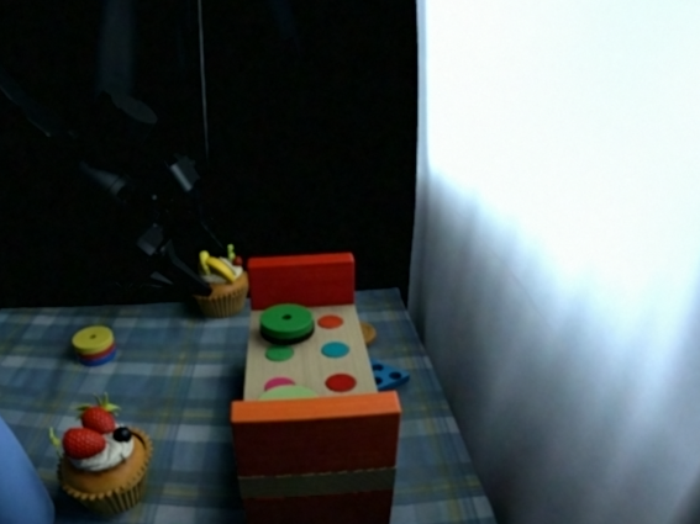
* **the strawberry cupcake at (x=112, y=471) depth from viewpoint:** 311 millimetres
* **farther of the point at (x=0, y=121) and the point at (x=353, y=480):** the point at (x=0, y=121)
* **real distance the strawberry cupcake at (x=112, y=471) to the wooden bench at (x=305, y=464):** 135 millimetres
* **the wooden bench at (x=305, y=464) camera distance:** 290 millimetres
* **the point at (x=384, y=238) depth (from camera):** 929 millimetres
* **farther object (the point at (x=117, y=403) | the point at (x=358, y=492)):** the point at (x=117, y=403)
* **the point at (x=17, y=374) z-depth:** 466 millimetres
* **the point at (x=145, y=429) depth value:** 411 millimetres
